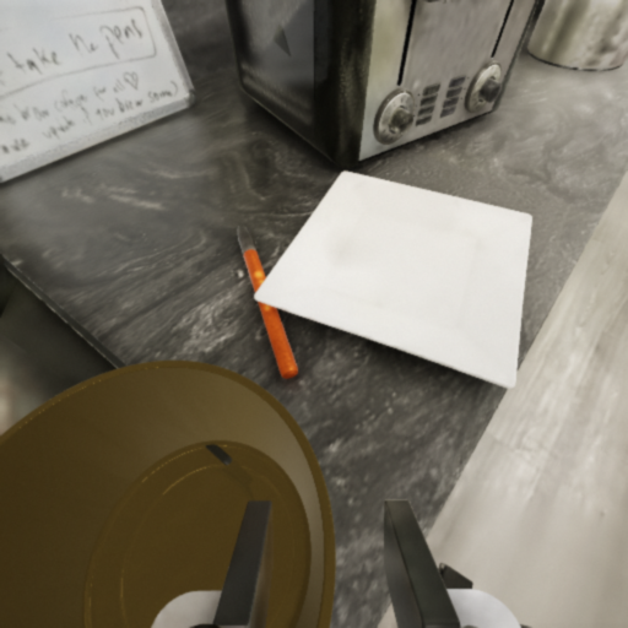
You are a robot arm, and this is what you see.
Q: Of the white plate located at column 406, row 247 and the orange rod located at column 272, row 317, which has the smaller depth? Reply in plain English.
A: In the comparison between the white plate located at column 406, row 247 and the orange rod located at column 272, row 317, the closer to the camera is the orange rod.
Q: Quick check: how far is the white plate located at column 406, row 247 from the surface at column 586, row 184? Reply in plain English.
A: The white plate located at column 406, row 247 and the surface at column 586, row 184 are 24.3 cm apart.
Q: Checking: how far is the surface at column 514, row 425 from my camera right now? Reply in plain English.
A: In this image, the depth of the surface at column 514, row 425 is roughly 106.7 cm.
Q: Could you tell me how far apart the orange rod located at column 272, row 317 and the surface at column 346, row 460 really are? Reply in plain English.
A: The Euclidean distance from the orange rod located at column 272, row 317 to the surface at column 346, row 460 measures 10.7 cm.
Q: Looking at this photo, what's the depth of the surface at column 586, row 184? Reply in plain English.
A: The surface at column 586, row 184 has a depth from the camera of 36.0 cm.
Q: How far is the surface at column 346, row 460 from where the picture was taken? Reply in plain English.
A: In camera coordinates, the surface at column 346, row 460 has a depth of 19.3 cm.
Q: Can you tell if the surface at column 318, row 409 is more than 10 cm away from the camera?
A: yes
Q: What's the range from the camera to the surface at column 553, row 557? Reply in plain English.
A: In camera coordinates, the surface at column 553, row 557 has a depth of 86.3 cm.
